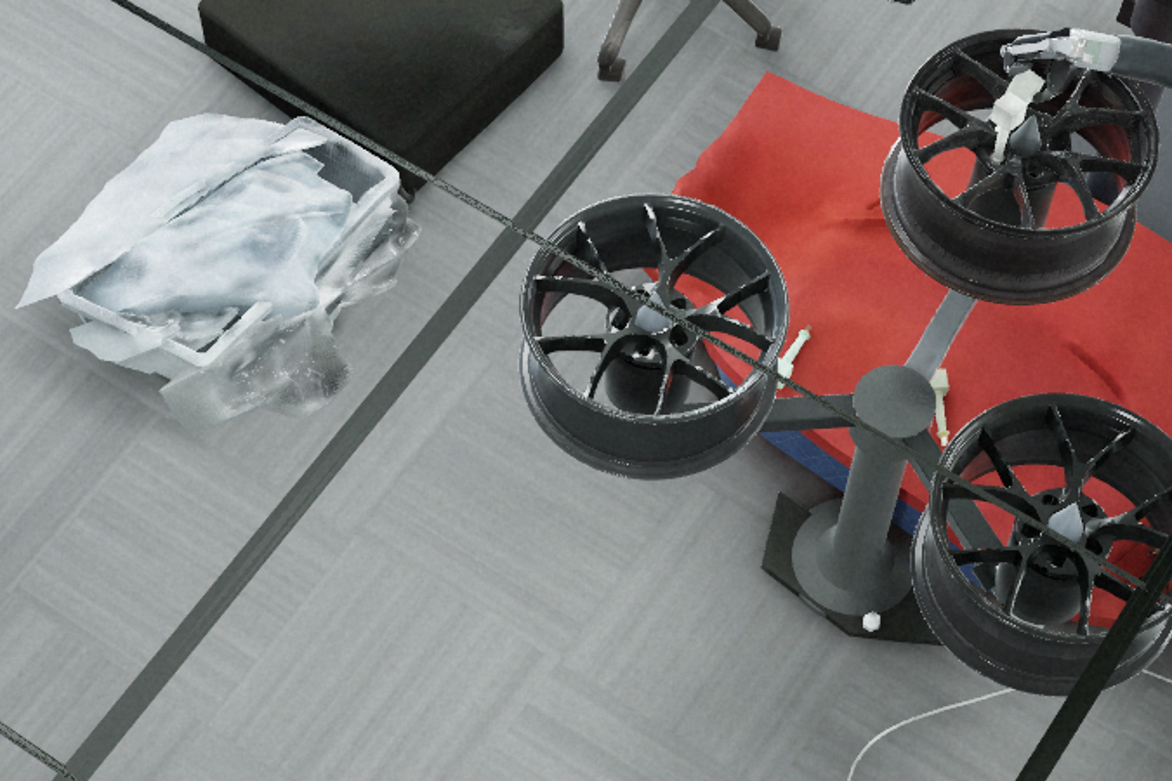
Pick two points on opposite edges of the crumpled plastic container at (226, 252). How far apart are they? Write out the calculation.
Actual size ≈ 58.1 cm
Edges: (117, 175), (331, 327)
Apparent size = √((331 - 117)² + (327 - 175)²) = 262 px
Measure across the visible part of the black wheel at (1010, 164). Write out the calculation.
Actual size ≈ 42.1 cm
Edges: (899, 127), (1135, 206)
Apparent size = √((1135 - 899)² + (206 - 127)²) = 249 px
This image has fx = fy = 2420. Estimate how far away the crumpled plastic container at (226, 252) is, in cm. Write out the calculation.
Depth = focal length · actual size / apparent size = 2420 · 58.1 / 262 = 536.6 cm
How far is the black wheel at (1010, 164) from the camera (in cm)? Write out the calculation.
Depth = focal length · actual size / apparent size = 2420 · 42.1 / 249 = 409.2 cm
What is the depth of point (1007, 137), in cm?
420.8
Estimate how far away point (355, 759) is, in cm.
473.2
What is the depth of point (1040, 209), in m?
4.28
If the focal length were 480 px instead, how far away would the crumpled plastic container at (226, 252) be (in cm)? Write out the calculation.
Depth = focal length · actual size / apparent size = 480 · 58.1 / 262 = 106.4 cm
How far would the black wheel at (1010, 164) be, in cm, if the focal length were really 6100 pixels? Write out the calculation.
Depth = focal length · actual size / apparent size = 6100 · 42.1 / 249 = 1031.4 cm
